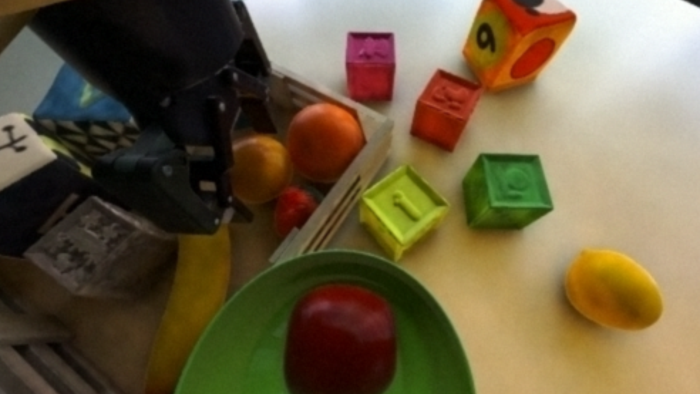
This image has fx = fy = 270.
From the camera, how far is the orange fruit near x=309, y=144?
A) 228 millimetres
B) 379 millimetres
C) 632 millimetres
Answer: A)
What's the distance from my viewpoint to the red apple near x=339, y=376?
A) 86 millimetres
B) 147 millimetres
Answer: B)
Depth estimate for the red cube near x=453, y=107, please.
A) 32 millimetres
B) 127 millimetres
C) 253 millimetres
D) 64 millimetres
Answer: C)
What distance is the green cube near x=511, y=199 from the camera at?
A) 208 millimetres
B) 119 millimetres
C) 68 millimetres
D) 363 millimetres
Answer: A)
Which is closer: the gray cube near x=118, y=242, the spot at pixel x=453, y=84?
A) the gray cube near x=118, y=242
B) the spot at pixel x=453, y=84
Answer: A)
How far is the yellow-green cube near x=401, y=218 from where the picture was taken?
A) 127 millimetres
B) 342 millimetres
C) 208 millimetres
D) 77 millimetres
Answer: C)
